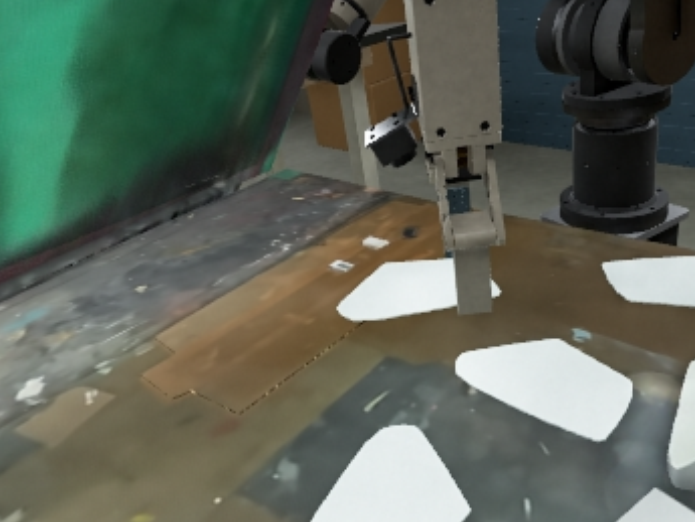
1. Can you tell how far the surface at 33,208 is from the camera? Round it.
22 inches
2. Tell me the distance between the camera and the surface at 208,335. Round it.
19 inches
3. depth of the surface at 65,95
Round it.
19 inches
